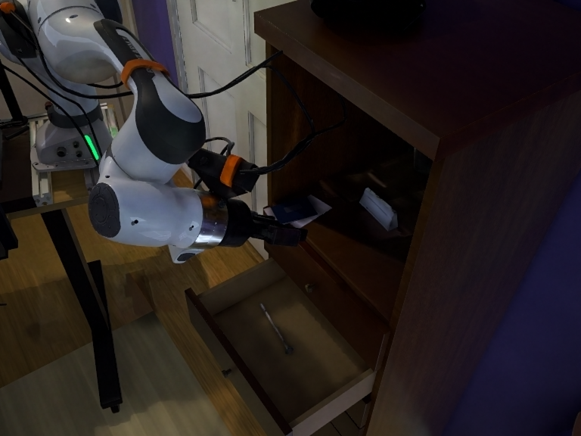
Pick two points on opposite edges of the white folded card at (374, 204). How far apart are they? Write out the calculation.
Actual size ≈ 9.4 cm
Endpoints: (363, 193), (397, 227)
Size in pixels = √((397 - 363)² + (227 - 193)²) = 48 px
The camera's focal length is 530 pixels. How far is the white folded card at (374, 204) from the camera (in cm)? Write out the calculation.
Depth = focal length × actual size / size in pixels = 530 × 9.4 / 48 = 103.8 cm
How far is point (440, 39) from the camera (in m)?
0.727
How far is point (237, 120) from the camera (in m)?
2.017
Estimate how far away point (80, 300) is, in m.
1.812
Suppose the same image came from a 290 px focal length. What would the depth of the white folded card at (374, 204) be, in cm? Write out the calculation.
Depth = focal length × actual size / size in pixels = 290 × 9.4 / 48 = 56.8 cm
